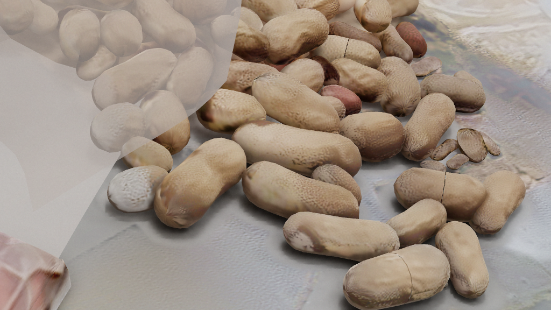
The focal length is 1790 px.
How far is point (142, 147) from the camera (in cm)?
60.2
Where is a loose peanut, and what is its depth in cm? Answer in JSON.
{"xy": [173, 198], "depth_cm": 57.9}
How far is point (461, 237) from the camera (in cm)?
59.4
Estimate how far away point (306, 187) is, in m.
0.595
